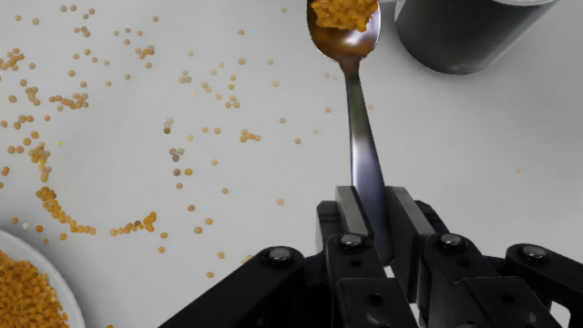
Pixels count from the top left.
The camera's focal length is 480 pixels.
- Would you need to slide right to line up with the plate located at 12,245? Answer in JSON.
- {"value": false}
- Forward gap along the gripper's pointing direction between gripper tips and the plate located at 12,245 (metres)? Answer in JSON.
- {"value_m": 0.117}
